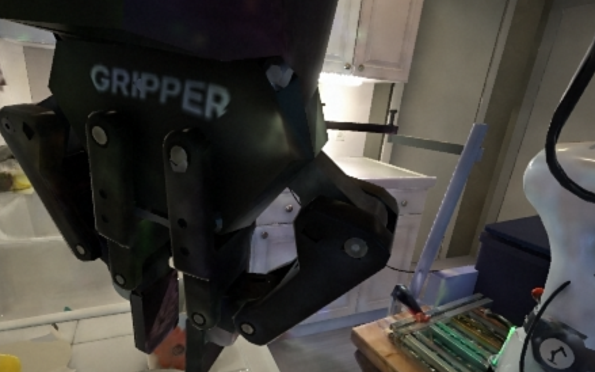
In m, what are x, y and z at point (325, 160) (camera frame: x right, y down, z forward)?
(0.006, -0.006, 0.087)

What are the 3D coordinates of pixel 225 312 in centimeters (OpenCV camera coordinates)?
(-2.6, 4.4, 10.7)

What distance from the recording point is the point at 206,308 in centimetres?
10.1

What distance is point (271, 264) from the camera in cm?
155.2

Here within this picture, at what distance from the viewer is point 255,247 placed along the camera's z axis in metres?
1.495

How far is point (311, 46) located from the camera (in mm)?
73

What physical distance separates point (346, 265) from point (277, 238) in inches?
58.37

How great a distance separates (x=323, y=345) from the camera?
174.4cm

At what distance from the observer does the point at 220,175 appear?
0.277 feet

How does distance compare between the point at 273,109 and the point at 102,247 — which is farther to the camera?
the point at 102,247

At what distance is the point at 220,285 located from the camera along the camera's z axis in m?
0.101

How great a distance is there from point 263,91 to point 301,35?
0.013m

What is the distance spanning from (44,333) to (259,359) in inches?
12.37

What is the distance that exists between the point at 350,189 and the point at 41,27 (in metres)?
0.072

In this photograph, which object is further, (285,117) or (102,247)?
(102,247)

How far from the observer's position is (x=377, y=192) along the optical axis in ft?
0.300

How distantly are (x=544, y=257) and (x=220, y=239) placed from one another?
826 millimetres

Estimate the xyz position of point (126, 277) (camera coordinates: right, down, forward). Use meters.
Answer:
(-0.063, 0.034, 0.111)

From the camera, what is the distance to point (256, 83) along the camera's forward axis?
0.072 m

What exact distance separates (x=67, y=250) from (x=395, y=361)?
2.629 ft
